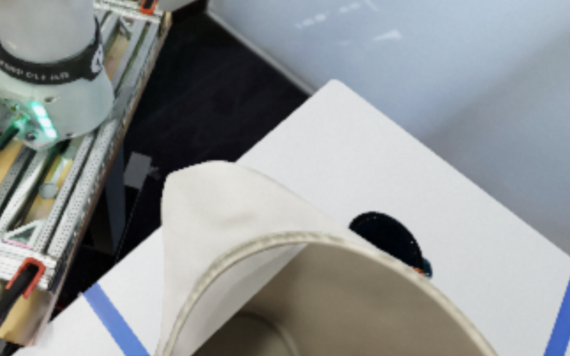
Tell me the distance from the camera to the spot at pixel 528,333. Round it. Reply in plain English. From the viewpoint of this photo, the spot at pixel 528,333 is 27 inches away.
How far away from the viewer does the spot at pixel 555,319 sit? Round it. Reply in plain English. Measured from the camera, the spot at pixel 555,319 is 28 inches away.
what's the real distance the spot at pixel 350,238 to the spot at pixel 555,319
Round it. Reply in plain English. The segment joining the spot at pixel 350,238 and the spot at pixel 555,319 has a length of 29 inches.
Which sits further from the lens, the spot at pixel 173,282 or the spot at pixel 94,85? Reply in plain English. Ranking the spot at pixel 94,85 and the spot at pixel 173,282 by depth, the farther comes out as the spot at pixel 94,85.
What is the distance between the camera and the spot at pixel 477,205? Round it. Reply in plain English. As far as I can tell, the spot at pixel 477,205 is 30 inches from the camera.
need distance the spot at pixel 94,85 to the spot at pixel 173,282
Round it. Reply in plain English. The distance from the spot at pixel 94,85 to the spot at pixel 173,282 is 17 inches.
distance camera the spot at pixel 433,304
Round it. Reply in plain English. Along the camera's viewing axis, the spot at pixel 433,304 is 4 inches out.
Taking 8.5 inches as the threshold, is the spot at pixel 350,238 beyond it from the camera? No.
